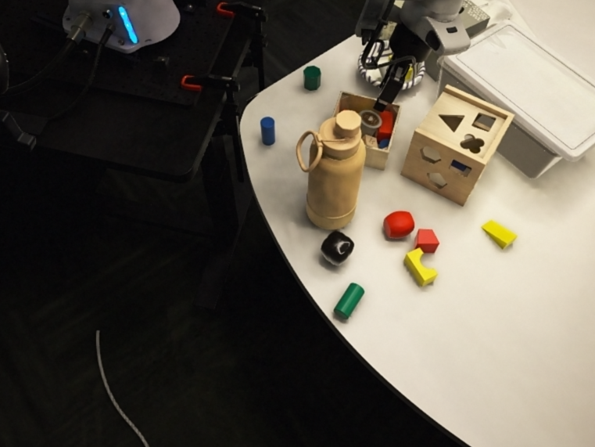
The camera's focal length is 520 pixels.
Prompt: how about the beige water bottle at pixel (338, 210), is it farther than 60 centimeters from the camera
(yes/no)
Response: yes

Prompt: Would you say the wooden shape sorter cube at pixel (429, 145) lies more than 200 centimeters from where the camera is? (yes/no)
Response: no

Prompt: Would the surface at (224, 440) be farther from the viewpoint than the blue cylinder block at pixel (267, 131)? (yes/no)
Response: yes

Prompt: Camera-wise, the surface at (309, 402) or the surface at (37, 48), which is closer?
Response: Going with the surface at (37, 48).

